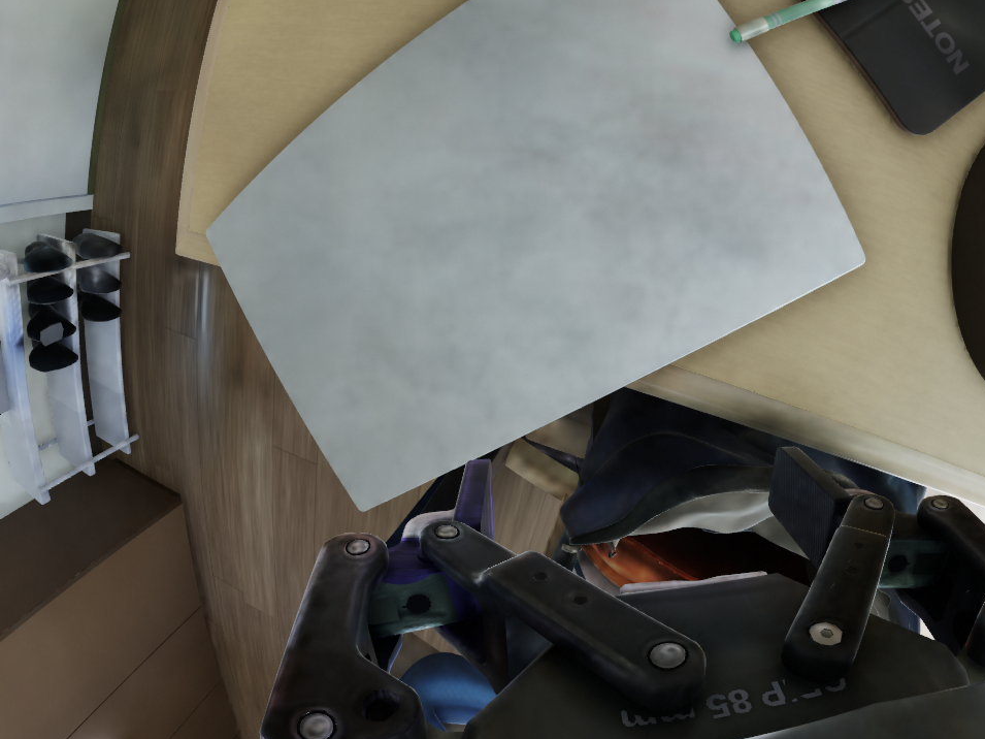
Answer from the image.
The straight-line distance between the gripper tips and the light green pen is 0.22 meters.
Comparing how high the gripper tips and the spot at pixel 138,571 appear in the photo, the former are higher.
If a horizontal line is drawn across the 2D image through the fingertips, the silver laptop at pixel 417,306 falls above it.
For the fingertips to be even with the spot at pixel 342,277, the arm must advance 0.16 meters.
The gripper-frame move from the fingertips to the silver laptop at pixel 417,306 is 0.10 meters to the left, 0.03 meters up and 0.14 meters forward.
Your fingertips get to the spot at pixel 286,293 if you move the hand 0.19 meters to the left, 0.04 meters up and 0.17 meters forward.
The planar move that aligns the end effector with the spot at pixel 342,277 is 0.15 meters to the left and 0.05 meters up.
